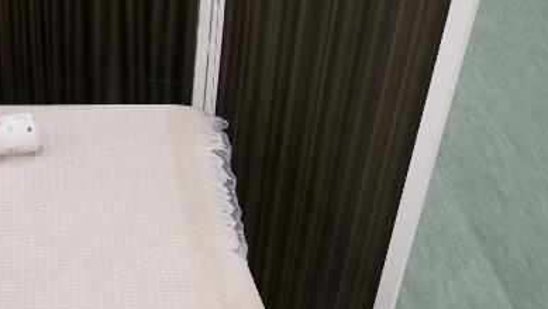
Measure how much further back pixel x=144, y=155 is relative to pixel x=23, y=295. Answer: Pixel x=144, y=155 is farther by 0.25 m.
distance from camera to pixel x=271, y=133? Answer: Close to 1.62 m.
What's the distance to pixel x=35, y=289 from the camera position? Answer: Maybe 1.17 m.
Measure pixel x=144, y=155 to pixel x=42, y=188, straight line. Answer: About 0.18 m apart.
